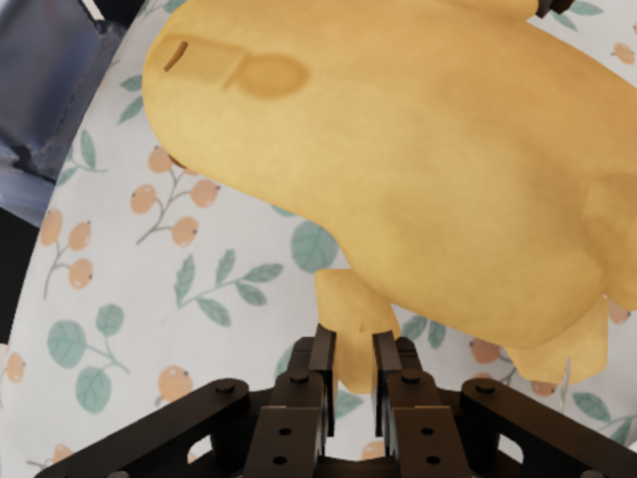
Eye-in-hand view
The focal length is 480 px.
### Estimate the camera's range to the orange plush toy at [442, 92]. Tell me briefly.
13.3 cm, roughly.

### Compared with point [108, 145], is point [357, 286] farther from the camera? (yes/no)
No.

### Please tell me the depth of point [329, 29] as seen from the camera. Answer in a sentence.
It's about 14.9 cm away.

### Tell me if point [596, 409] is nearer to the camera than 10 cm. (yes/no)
No.

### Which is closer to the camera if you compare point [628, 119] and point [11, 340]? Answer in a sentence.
The nearer one is point [628, 119].

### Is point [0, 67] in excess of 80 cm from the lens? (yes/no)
No.

